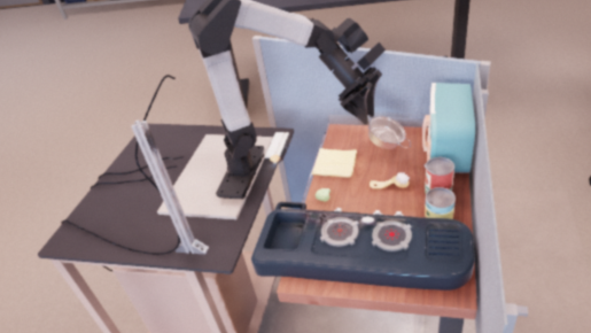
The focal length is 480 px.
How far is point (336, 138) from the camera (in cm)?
135.1
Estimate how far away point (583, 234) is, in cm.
194.8
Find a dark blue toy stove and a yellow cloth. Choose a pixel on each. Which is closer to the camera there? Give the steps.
Dark blue toy stove: pixel (287, 239), depth ≈ 105.1 cm
Yellow cloth: pixel (343, 162), depth ≈ 125.1 cm
Compare the depths: 105.1 < 125.1
Closer to the camera: dark blue toy stove
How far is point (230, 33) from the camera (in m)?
0.977
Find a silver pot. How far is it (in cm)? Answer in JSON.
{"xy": [378, 129], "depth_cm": 126.1}
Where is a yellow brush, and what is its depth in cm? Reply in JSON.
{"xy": [402, 177], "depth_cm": 116.2}
